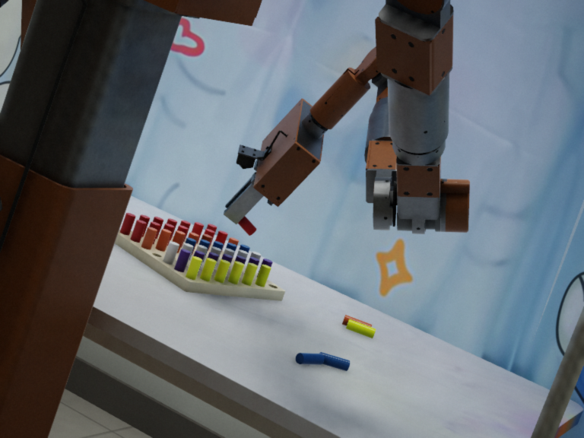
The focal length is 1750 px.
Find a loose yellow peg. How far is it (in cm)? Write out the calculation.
Location: (369, 332)
Endpoints: (347, 323), (374, 333)
Size in pixels = √((374 − 347)² + (333 − 323)²) = 29 px
Physical size ≈ 4.0 cm
Distance = focal length × physical size / size in pixels = 1750 × 4.0 / 29 = 241.4 cm
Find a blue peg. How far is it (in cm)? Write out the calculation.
Location: (329, 359)
Endpoints: (324, 358), (349, 366)
Size in pixels = √((349 − 324)² + (366 − 358)²) = 26 px
Physical size ≈ 3.5 cm
Distance = focal length × physical size / size in pixels = 1750 × 3.5 / 26 = 235.6 cm
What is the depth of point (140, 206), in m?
2.726
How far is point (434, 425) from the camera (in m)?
2.147
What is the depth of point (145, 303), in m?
2.216
